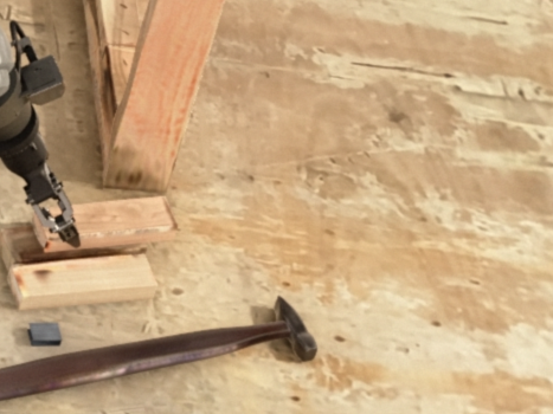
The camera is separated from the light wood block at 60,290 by 12.2ft.
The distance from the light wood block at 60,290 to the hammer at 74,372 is 0.4ft.
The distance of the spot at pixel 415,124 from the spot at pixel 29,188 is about 2.0ft.
